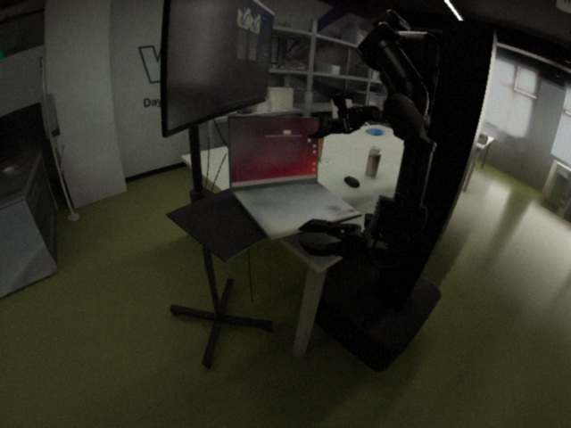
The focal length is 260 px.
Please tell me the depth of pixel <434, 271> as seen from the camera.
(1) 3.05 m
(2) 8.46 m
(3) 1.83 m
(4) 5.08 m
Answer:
(3) 1.83 m
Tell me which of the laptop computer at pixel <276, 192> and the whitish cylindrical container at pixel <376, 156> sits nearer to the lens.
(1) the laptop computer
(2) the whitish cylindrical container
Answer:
(1) the laptop computer
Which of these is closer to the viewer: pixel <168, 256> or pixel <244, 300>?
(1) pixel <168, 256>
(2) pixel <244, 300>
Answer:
(2) pixel <244, 300>
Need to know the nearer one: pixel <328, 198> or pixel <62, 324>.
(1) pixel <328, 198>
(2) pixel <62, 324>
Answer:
(1) pixel <328, 198>
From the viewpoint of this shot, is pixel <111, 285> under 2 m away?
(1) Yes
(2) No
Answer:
(1) Yes
